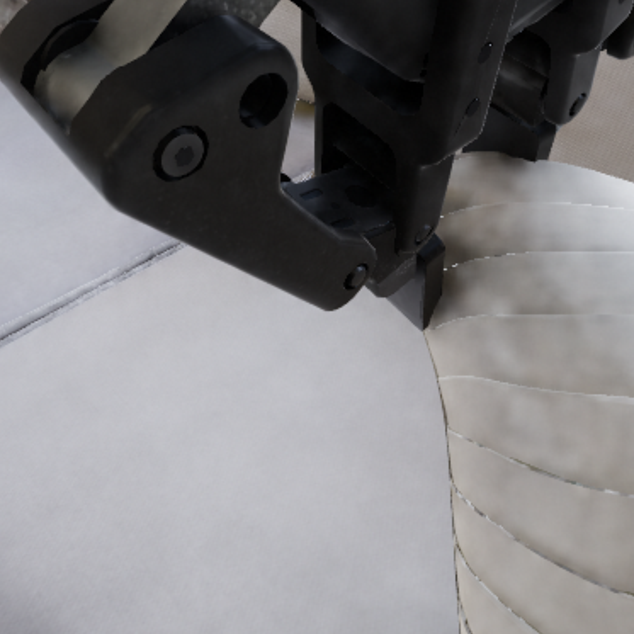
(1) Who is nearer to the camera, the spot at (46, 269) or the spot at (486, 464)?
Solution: spot at (486, 464)
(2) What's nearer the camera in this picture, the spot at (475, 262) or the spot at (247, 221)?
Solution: spot at (247, 221)
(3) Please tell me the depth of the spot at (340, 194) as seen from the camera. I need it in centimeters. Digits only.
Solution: 10.4
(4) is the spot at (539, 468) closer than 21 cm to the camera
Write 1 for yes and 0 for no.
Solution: 1
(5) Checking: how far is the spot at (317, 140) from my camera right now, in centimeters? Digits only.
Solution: 10.9
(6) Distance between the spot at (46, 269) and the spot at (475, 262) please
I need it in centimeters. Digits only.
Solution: 39.3
